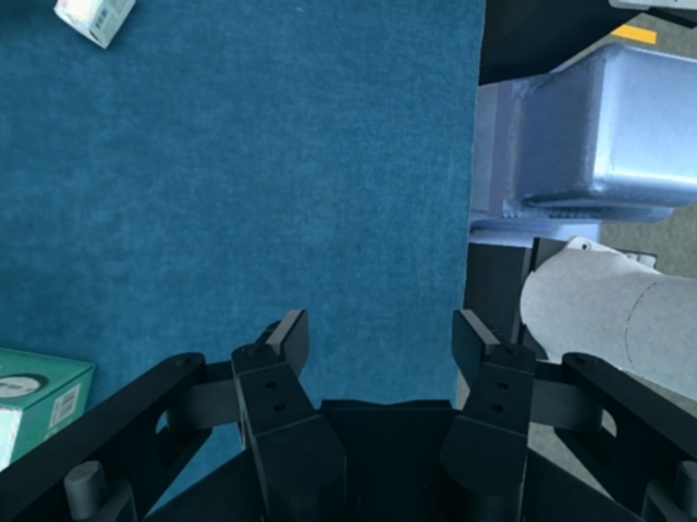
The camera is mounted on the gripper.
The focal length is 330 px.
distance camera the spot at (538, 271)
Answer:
42.5 centimetres
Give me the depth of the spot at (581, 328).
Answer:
35.3 centimetres
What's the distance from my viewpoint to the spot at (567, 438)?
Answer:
8.9 centimetres
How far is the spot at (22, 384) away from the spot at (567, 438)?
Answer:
43.0 centimetres
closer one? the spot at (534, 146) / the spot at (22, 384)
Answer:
the spot at (22, 384)
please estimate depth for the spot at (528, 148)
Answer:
53.7 centimetres
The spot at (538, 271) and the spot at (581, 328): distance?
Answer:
9.7 centimetres
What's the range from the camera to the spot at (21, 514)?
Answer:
5.4 centimetres
